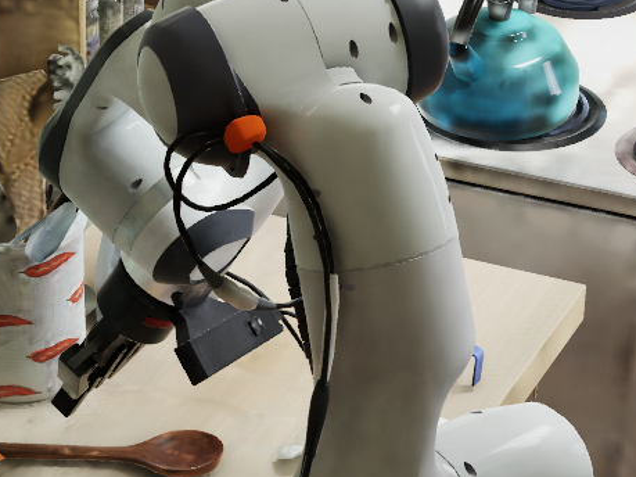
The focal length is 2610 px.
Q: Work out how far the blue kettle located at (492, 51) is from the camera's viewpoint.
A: approx. 9.8 ft
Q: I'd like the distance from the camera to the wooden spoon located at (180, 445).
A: approx. 8.0 ft
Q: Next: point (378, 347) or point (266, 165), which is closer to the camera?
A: point (378, 347)
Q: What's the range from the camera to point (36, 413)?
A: approx. 8.2 ft
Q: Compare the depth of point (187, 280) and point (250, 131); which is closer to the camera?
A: point (250, 131)
